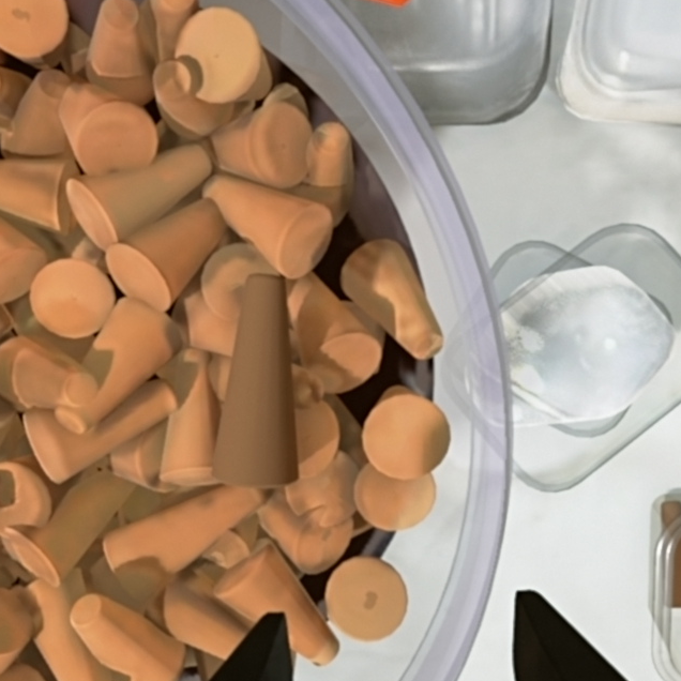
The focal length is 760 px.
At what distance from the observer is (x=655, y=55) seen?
23.4 cm

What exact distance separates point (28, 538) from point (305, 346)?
70mm

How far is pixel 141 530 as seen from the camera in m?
0.165

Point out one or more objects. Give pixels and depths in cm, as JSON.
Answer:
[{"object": "clear plastic container", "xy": [637, 329], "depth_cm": 25.0}]

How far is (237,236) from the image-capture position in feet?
0.603

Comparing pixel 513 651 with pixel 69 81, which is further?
pixel 69 81

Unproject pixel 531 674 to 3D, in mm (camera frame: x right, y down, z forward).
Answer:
(24, 42, 92)

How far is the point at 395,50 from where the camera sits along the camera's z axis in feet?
0.843

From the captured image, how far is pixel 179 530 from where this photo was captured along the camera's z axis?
0.540 ft

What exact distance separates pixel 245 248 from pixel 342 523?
0.210 ft

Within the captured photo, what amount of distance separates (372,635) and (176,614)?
45 mm

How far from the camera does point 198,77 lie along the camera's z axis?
15.2 cm

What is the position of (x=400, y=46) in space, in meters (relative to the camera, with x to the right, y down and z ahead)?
(0.020, -0.095, 0.257)

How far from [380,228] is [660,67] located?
11.6 cm

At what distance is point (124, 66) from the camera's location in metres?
0.164

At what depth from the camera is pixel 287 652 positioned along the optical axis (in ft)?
0.351
